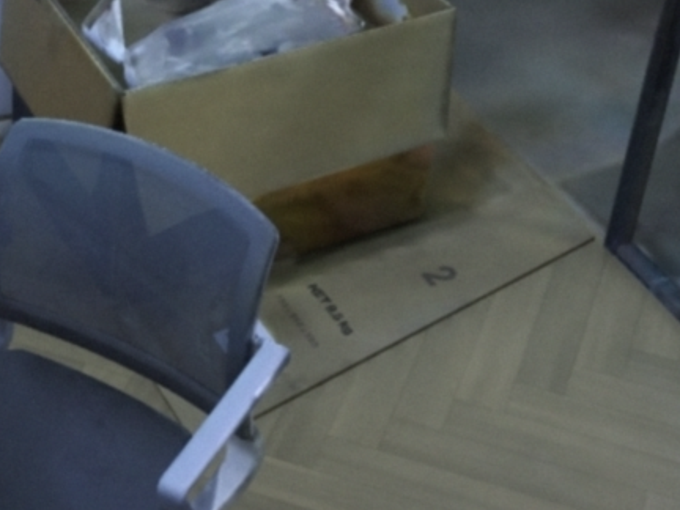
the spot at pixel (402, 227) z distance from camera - 377cm
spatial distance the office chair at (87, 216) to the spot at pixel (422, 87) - 112cm
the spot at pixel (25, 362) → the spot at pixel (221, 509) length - 37cm
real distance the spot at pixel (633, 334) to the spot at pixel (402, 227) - 53cm
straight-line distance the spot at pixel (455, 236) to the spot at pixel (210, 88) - 75cm
